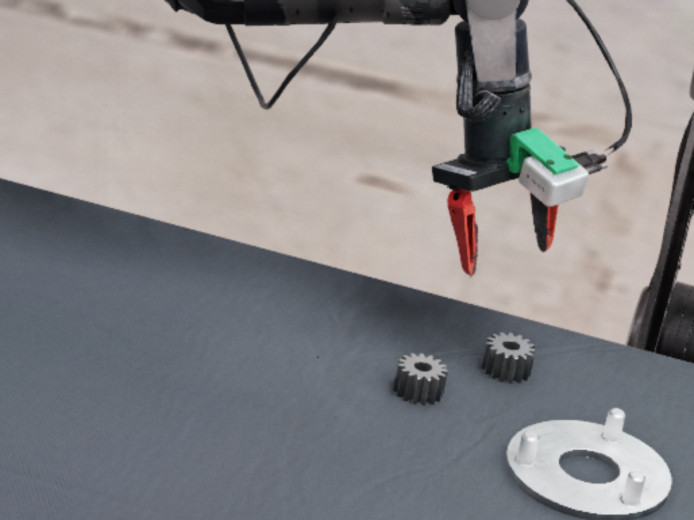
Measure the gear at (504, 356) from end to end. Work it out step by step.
Real size ≈ 4.2 cm
Edge pixels: (484, 352), (533, 363)
Size in the image = √((533 − 484)² + (363 − 352)²) = 50 px
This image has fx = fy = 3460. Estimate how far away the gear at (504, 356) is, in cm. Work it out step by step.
Distance from the camera = focal length × real size ÷ size in the image = 3460 × 4.2 ÷ 50 = 290.6 cm
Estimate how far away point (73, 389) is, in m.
2.82
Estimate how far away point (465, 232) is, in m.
2.87
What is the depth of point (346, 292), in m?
3.03
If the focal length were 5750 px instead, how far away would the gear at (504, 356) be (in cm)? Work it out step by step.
Distance from the camera = focal length × real size ÷ size in the image = 5750 × 4.2 ÷ 50 = 483.0 cm
